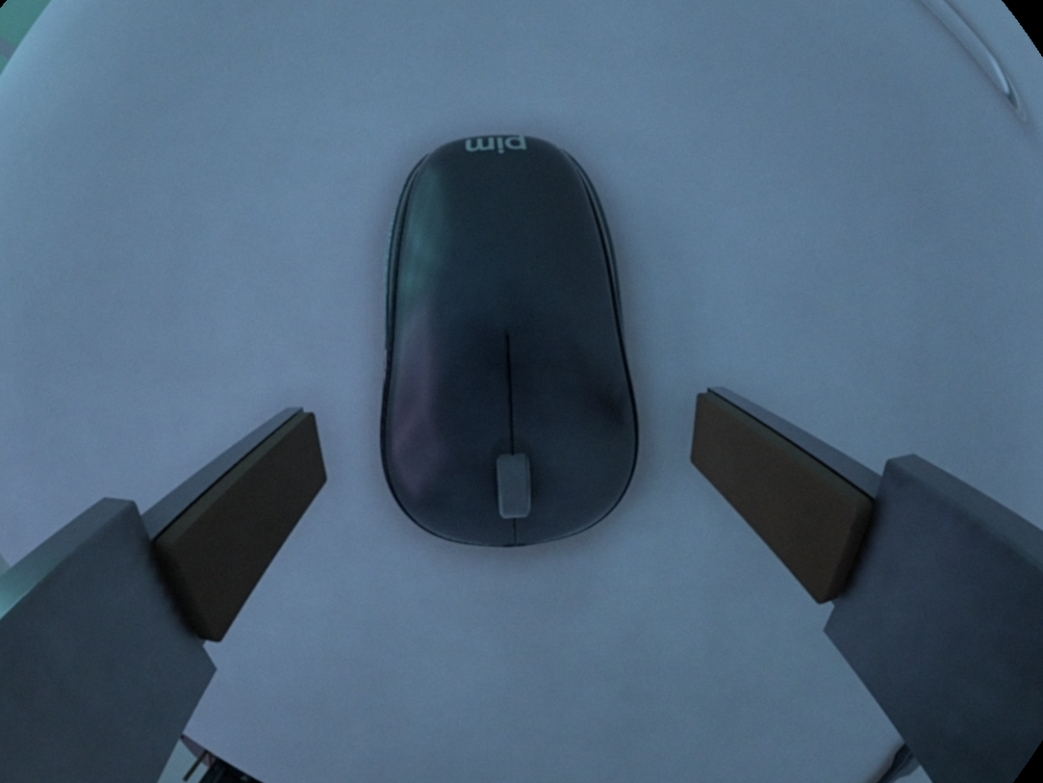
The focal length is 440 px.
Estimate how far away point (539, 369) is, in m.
0.081
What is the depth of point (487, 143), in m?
0.084
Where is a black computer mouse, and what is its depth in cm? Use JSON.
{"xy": [469, 354], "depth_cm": 8.0}
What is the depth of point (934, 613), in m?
0.025
